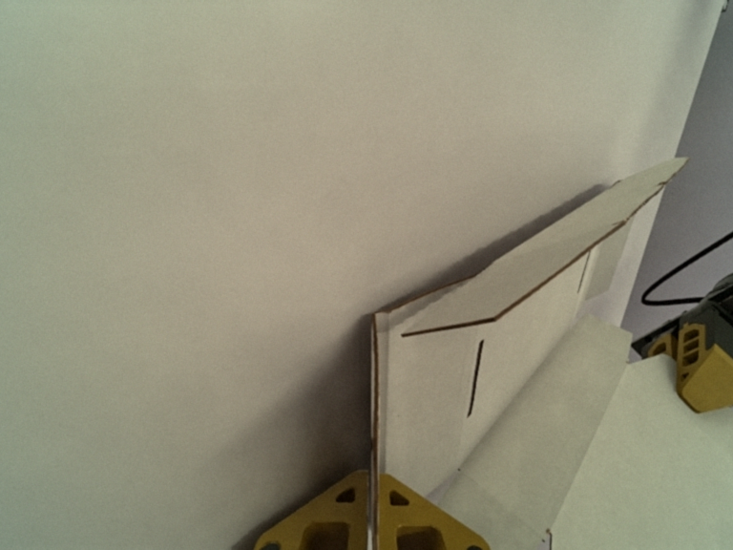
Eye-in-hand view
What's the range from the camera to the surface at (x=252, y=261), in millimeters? The surface at (x=252, y=261) sits about 68 millimeters away.
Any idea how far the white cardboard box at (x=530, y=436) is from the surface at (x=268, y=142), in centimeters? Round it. Around 18 centimeters.
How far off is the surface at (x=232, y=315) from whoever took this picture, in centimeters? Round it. I'd say 7 centimeters.
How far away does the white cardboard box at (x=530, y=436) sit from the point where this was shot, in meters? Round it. About 0.17 meters from the camera.
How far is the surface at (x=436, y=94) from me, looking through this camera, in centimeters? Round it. Close to 9 centimeters.
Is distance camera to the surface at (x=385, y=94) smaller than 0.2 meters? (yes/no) Yes
